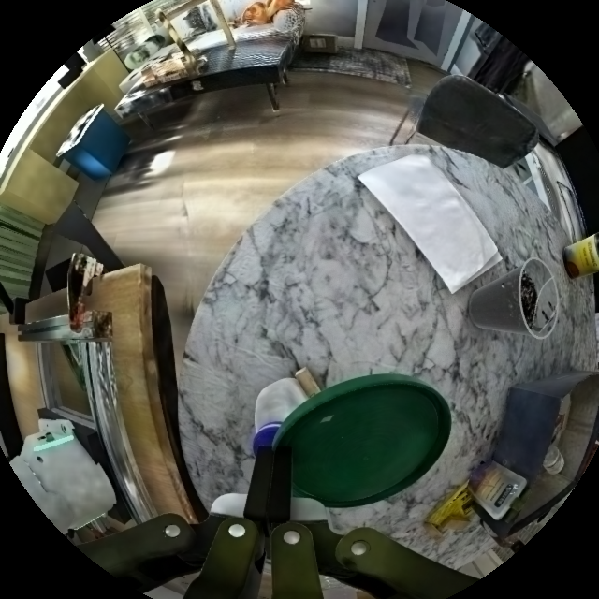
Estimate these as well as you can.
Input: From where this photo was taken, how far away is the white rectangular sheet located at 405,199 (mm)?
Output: It's about 303mm away.
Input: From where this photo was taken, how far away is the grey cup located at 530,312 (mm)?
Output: It's about 184mm away.
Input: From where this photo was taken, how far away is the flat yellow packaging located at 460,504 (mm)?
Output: It's about 228mm away.
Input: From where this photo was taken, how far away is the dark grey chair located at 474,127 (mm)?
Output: It's about 466mm away.
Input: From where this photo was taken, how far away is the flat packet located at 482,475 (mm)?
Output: It's about 216mm away.
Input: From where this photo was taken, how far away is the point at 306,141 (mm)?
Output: It's about 1166mm away.
